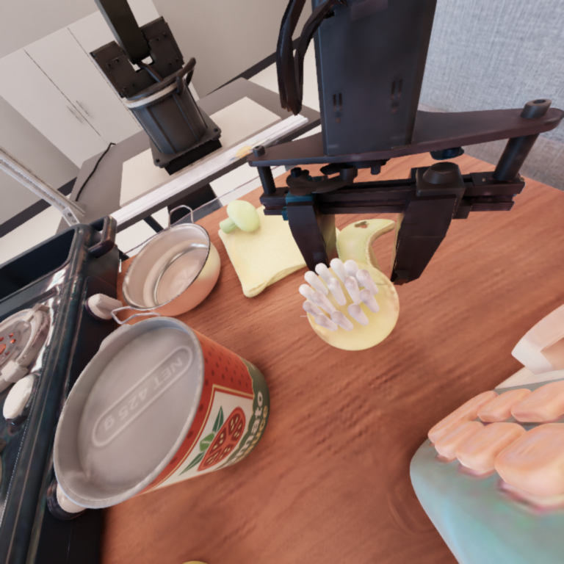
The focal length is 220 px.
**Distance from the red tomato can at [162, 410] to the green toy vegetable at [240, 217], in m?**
About 0.165m.

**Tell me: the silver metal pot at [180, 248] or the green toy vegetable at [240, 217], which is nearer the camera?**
The green toy vegetable, I think.

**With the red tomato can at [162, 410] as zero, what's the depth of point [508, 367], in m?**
0.034m farther.

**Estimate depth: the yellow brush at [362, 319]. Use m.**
Close to 0.088m.

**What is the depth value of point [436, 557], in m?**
0.094m from the camera.

